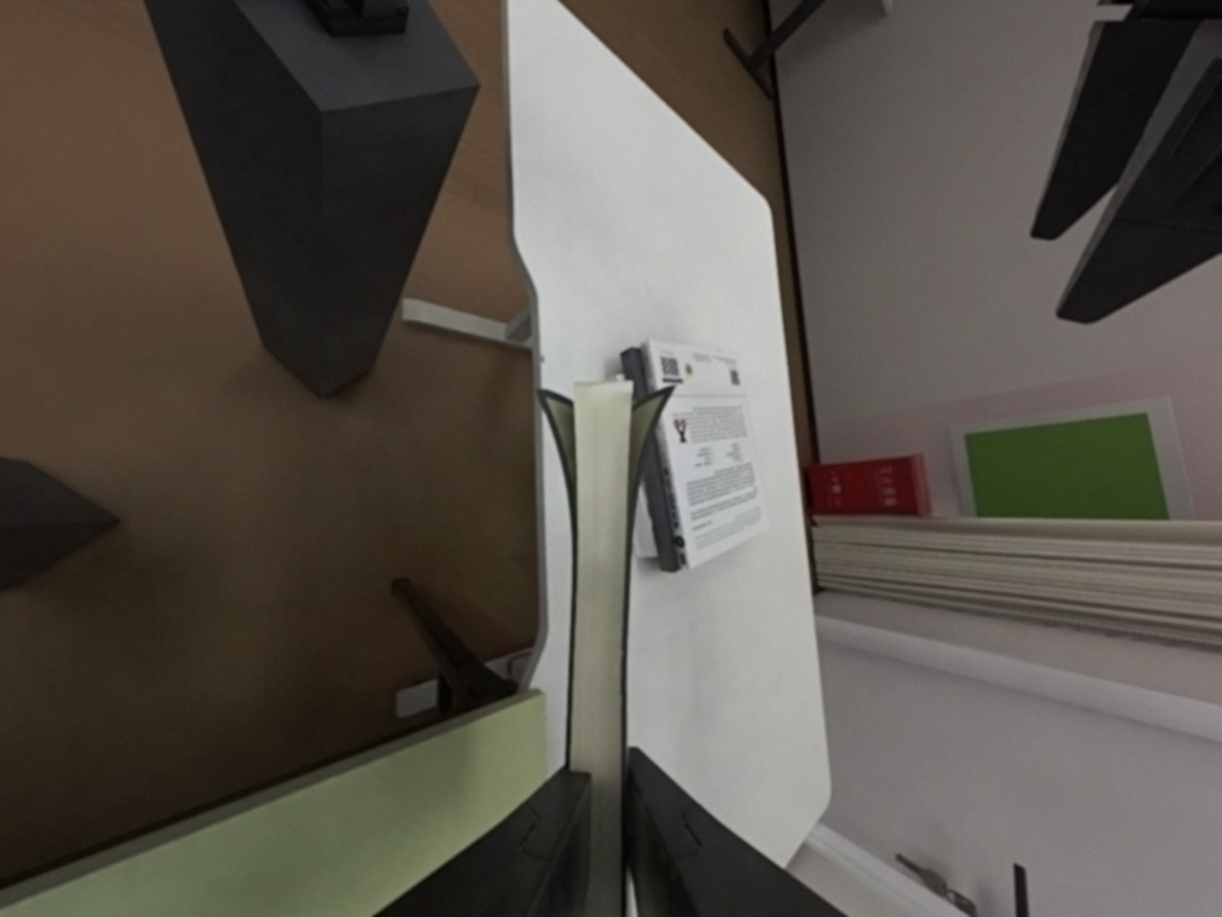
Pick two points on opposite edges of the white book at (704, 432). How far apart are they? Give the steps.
Actual size: about 25.3 cm
Endpoints: (689, 345), (725, 550)
Apparent size = sqrt((725 - 689)^2 + (550 - 345)^2) = 208 px
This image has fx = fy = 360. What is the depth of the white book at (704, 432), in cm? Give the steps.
Depth = focal length * actual size / apparent size = 360 * 25.3 / 208 = 43.8 cm
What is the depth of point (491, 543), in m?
1.013
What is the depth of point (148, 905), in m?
0.175
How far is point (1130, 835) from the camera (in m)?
0.680
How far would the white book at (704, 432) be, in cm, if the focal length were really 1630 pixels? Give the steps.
Depth = focal length * actual size / apparent size = 1630 * 25.3 / 208 = 198.3 cm
